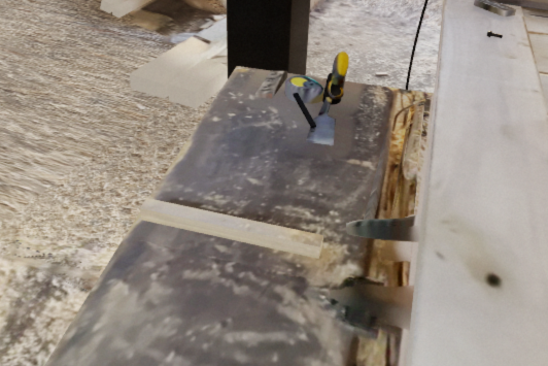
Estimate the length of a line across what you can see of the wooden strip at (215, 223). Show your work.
True span ≈ 26.3 cm
Endpoints: (140, 207), (322, 247)
Span in the image = √((322 - 140)² + (247 - 207)²) = 186 px
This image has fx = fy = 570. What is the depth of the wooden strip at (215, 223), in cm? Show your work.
Distance from the camera = focal length · true span / span in the image = 570 · 26.3 / 186 = 80.6 cm
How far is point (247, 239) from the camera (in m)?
0.785
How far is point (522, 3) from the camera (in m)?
1.115
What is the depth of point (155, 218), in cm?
80.8
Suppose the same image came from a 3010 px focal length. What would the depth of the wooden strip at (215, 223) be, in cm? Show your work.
Distance from the camera = focal length · true span / span in the image = 3010 · 26.3 / 186 = 425.6 cm
